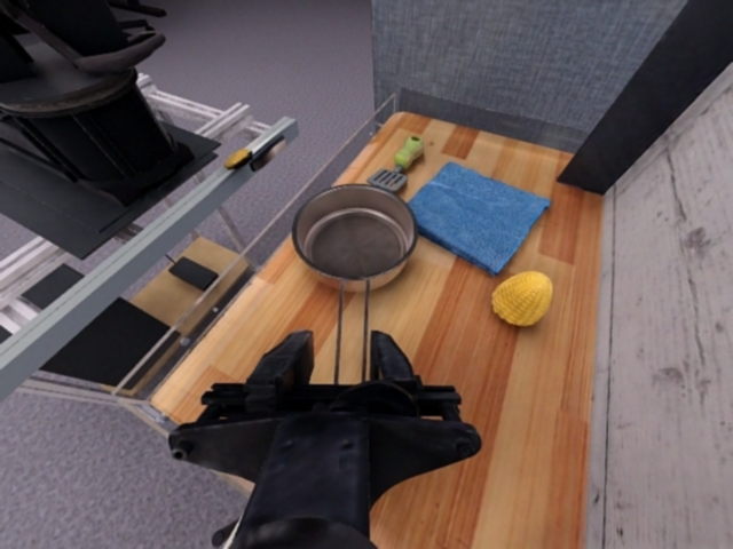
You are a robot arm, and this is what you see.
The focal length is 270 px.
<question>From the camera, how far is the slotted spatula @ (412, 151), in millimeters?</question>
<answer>Somewhere near 282 mm.</answer>
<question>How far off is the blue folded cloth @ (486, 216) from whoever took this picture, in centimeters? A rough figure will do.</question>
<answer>25 cm, roughly.</answer>
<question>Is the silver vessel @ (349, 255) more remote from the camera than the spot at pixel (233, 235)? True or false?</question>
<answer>False.</answer>
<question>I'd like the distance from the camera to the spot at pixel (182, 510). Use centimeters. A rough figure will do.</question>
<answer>The camera is 60 cm from the spot at pixel (182, 510).</answer>
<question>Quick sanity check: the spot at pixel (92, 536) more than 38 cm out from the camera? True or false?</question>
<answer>True.</answer>
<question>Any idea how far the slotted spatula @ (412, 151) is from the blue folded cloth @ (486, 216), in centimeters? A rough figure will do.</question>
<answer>roughly 10 cm</answer>
